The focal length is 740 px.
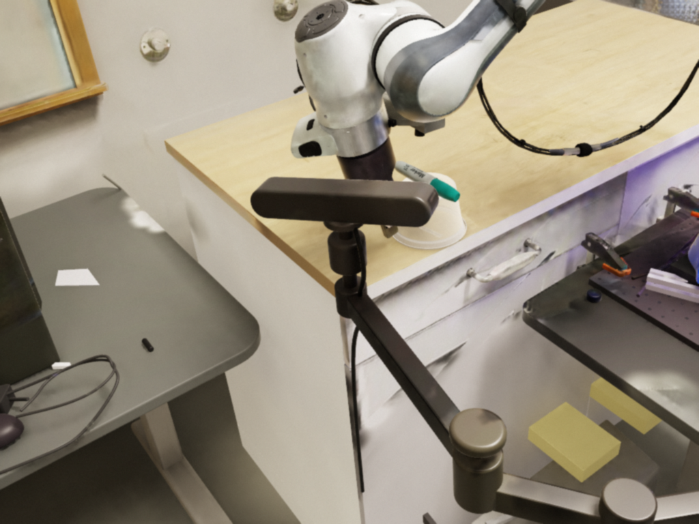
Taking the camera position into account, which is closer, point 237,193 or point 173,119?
point 237,193

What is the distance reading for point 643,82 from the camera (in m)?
1.534

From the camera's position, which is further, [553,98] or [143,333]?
[553,98]

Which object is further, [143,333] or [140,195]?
[140,195]

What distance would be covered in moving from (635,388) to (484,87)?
2.480ft

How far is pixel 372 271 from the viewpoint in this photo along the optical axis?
1.072m

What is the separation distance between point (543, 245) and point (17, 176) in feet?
3.830

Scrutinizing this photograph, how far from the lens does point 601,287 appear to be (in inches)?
48.92

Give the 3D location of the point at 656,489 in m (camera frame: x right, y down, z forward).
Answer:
(0.748, 0.555, 1.804)

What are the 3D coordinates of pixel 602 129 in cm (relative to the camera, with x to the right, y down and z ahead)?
(47.0, -24.6, 137.5)

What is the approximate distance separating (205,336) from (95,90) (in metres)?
0.718

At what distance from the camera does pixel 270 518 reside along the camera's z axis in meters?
1.809

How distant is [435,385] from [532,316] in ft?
2.113

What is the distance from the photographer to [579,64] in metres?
1.634

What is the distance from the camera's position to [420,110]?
831 millimetres

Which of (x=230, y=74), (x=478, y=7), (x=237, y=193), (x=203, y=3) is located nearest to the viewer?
(x=478, y=7)

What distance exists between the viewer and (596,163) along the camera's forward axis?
1277mm

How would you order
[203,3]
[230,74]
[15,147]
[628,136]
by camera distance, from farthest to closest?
[230,74] > [203,3] > [15,147] > [628,136]

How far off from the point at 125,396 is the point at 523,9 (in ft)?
2.677

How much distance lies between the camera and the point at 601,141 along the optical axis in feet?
4.395

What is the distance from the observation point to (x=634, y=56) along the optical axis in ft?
5.398

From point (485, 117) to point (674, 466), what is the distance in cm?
104.7

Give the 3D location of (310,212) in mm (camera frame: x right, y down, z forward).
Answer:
(-35, -45, 670)
